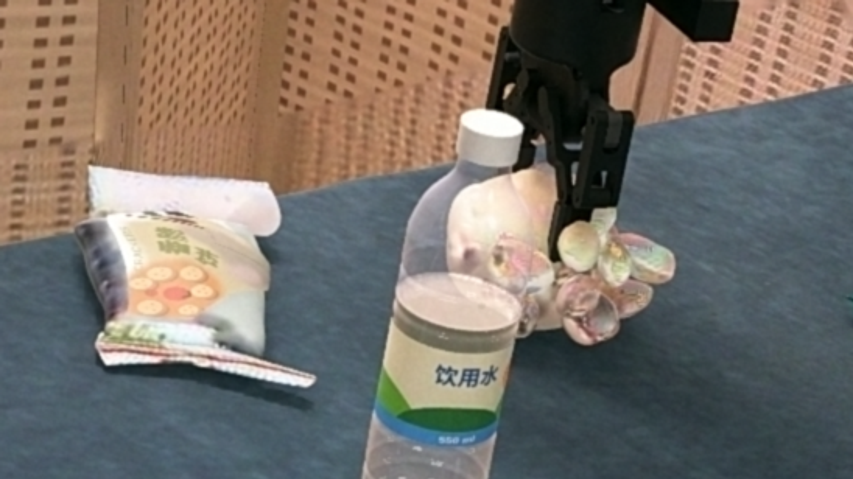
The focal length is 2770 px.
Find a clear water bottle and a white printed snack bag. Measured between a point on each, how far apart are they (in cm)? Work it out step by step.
Clear water bottle: at (428, 363), depth ≈ 136.0 cm
White printed snack bag: at (170, 268), depth ≈ 156.8 cm
Difference across the image ≈ 17.0 cm
Depth difference = 156.8 − 136.0 = 20.8 cm
Straight-line distance = √(difference across the image² + depth difference²) = √(17.0² + 20.8²) = 26.9 cm
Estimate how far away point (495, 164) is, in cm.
132.8
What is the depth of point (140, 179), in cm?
165.4
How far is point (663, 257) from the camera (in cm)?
162.9
